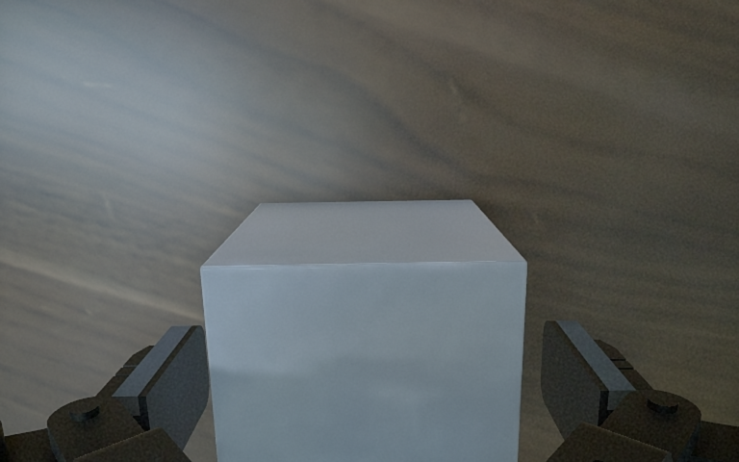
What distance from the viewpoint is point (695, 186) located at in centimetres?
17.9

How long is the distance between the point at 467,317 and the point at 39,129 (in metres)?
0.140

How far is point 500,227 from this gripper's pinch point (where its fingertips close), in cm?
5.8

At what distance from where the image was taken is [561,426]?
13.3cm

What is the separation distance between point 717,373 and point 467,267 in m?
0.130

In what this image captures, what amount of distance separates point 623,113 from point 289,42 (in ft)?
0.331

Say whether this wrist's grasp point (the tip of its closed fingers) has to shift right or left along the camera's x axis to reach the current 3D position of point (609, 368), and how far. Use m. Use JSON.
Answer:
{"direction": "right", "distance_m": 0.047}

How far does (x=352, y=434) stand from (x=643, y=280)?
0.113 m

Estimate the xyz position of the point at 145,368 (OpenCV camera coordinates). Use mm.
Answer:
(-46, 28, 121)

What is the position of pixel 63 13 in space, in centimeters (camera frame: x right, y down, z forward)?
(-8.8, -6.2, 16.7)

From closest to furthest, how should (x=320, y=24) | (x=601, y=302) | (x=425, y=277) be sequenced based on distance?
(x=425, y=277) < (x=320, y=24) < (x=601, y=302)

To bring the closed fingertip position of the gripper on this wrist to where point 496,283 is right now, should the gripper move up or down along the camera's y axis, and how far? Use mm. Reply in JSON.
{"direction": "up", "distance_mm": 20}

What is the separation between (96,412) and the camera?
4.01 inches

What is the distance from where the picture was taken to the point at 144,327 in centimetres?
19.1

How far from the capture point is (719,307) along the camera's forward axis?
0.189m

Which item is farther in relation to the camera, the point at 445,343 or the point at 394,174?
the point at 394,174

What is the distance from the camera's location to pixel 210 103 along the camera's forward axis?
17.3 cm

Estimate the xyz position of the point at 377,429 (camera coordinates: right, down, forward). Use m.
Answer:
(0.002, 0.043, 0.125)

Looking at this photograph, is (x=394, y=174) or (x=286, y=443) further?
(x=394, y=174)

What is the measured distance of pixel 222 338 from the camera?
12.0cm

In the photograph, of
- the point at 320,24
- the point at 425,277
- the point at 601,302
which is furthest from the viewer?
the point at 601,302

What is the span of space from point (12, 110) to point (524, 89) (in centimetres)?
15.2

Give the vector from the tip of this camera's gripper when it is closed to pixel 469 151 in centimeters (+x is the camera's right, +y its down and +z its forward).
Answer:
(2.9, -5.5, 2.3)

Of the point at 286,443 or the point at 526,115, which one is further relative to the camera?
the point at 526,115

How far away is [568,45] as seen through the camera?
0.169 meters

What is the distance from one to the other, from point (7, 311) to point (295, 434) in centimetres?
12.1

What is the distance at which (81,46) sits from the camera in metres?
0.170
